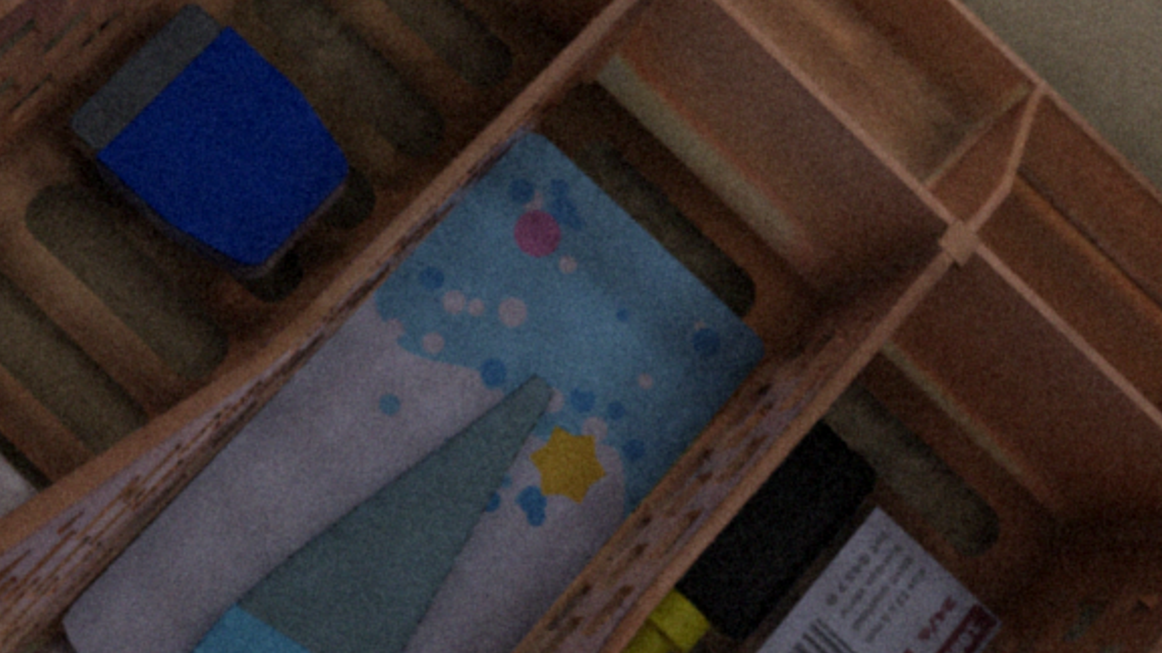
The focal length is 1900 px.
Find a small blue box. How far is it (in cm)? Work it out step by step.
Position in the image: (230, 164)
Endpoints: (127, 60), (302, 235)
Span in the image = √((302 - 127)² + (235 - 60)²) = 247 px
True span ≈ 5.4 cm
Distance from the camera = focal length · true span / span in the image = 1900 · 5.4 / 247 = 41.5 cm
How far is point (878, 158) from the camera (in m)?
0.373
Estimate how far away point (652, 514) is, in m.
0.412
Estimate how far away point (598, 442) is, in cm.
42.3
